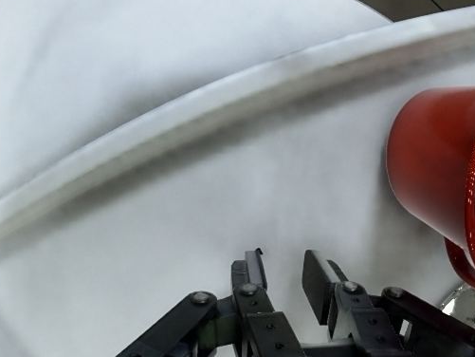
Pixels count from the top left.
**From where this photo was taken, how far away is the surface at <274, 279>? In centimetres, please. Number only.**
19.7

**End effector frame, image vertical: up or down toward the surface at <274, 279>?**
down

